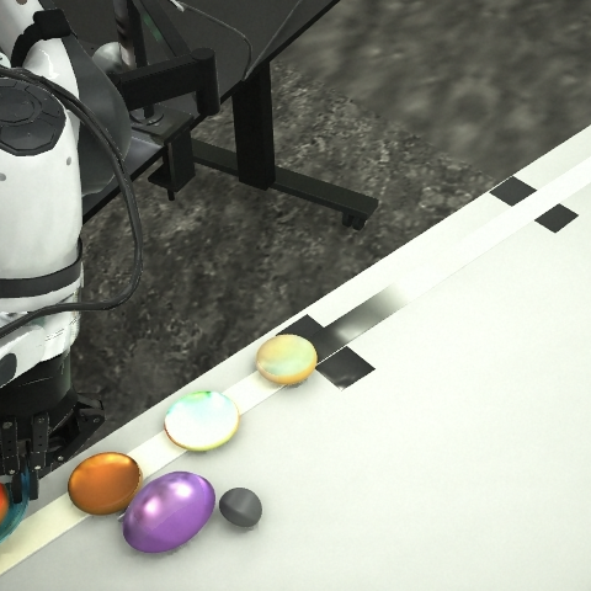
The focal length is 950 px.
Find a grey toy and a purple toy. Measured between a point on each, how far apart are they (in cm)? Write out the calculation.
Grey toy: pixel (246, 510), depth ≈ 83.1 cm
Purple toy: pixel (188, 506), depth ≈ 80.8 cm
Offset across the image ≈ 4.7 cm
Depth offset = 83.1 - 80.8 = 2.3 cm
Straight-line distance = √(offset across the image² + depth offset²) = √(4.7² + 2.3²) = 5.2 cm
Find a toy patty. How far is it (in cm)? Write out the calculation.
Pixel: (110, 482)
Edges: (79, 509), (131, 457)
Span in pixels = √((131 - 79)² + (509 - 457)²) = 74 px
Actual span ≈ 6.6 cm
Distance from the camera = focal length × actual span / span in pixels = 950 × 6.6 / 74 = 84.7 cm
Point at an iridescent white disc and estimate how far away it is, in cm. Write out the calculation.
Pixel: (214, 420)
Edges: (164, 421), (238, 421)
Span in pixels = 238 - 164 = 74 px
Actual span ≈ 7.1 cm
Distance from the camera = focal length × actual span / span in pixels = 950 × 7.1 / 74 = 91.1 cm
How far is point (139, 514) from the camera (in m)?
0.799
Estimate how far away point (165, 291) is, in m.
2.199
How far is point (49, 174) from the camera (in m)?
0.583
